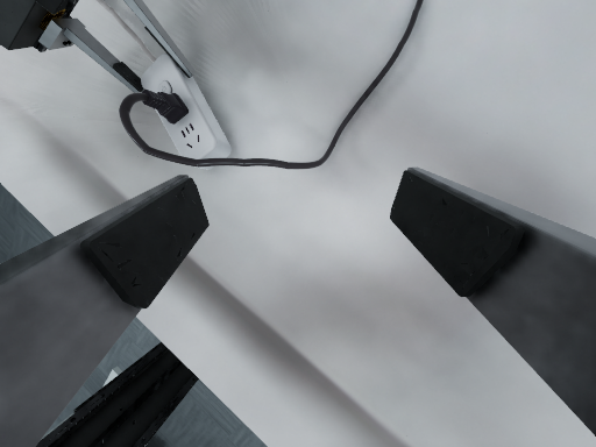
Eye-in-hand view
camera-to-black power cord at x=142, y=97 distance (meters): 0.144
camera-to-surface at x=434, y=380 distance (meters): 0.202
camera-to-surface at x=129, y=226 distance (meters): 0.044
camera-to-surface at x=218, y=114 distance (meters): 0.226
camera-to-black power plug at x=176, y=107 distance (meters): 0.174
